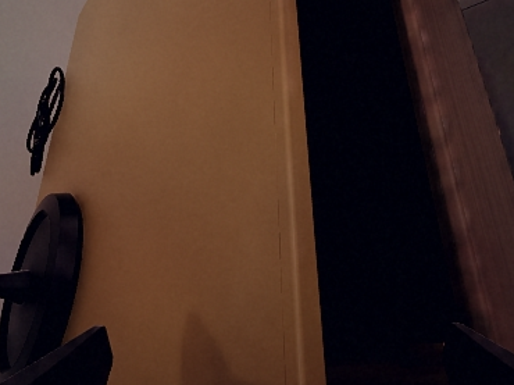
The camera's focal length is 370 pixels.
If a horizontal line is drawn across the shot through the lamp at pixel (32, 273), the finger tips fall below it.
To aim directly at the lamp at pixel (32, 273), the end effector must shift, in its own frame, down.
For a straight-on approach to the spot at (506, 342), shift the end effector 8 centimetres right and 1 centimetre down.
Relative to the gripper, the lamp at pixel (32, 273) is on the left.
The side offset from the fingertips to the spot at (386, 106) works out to 9 centimetres right.
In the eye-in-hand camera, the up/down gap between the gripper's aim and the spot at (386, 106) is 3 centimetres up.
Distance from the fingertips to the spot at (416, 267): 15 centimetres.
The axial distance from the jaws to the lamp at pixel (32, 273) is 16 centimetres.
